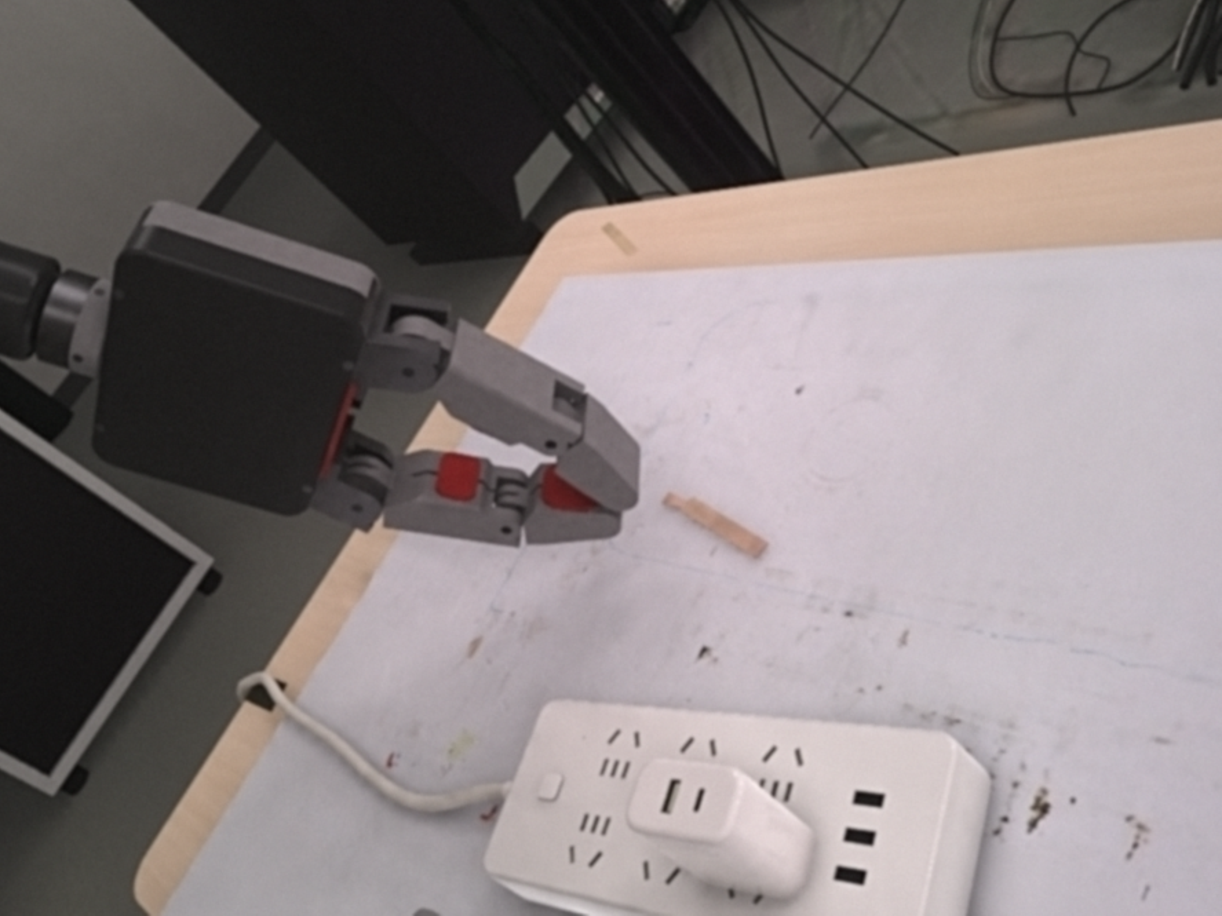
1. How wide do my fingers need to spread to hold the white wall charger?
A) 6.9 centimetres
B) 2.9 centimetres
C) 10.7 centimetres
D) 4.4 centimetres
A
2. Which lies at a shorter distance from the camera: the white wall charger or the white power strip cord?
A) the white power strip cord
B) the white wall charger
B
